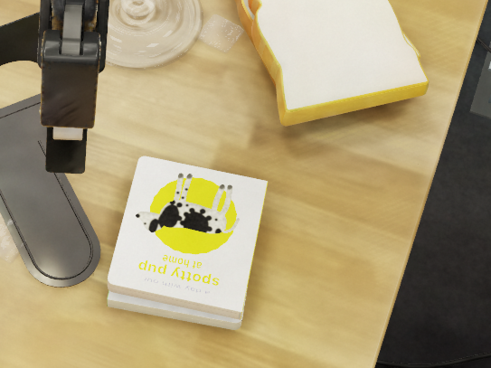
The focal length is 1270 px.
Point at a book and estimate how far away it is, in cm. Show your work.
Location: (188, 244)
Edge pixels: (121, 223), (253, 250)
Size in the image = √((253 - 121)² + (250 - 223)²) = 135 px
True size ≈ 8.9 cm
Distance from the camera = focal length × true size / size in the image = 1270 × 8.9 / 135 = 83.7 cm
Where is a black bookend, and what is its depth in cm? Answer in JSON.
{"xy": [21, 143], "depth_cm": 90.5}
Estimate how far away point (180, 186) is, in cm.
86.2
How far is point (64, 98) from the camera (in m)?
0.62
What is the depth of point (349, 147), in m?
0.91
